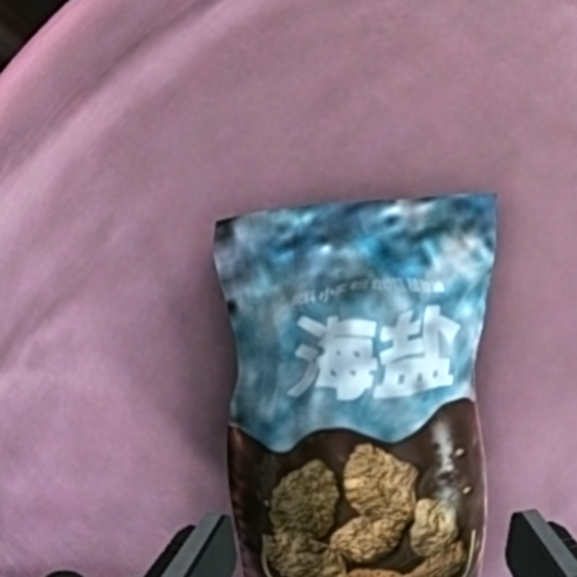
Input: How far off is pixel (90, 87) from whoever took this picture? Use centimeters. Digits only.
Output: 14.8
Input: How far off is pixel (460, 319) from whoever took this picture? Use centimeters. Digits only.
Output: 10.7
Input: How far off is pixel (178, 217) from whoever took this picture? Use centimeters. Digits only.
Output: 14.3
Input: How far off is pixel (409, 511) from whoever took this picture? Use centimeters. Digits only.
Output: 10.1
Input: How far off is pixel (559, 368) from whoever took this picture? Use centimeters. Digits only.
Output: 11.9
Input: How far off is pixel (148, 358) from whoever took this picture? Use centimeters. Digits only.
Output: 14.6
